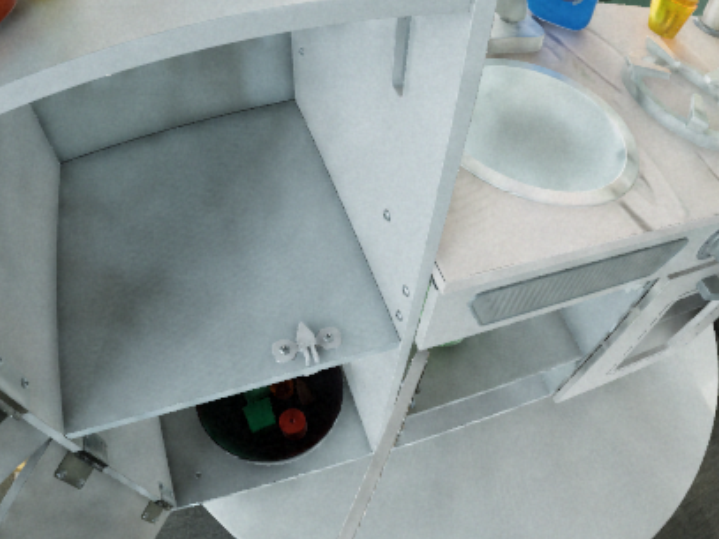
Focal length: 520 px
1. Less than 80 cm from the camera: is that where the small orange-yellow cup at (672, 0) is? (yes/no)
Yes.
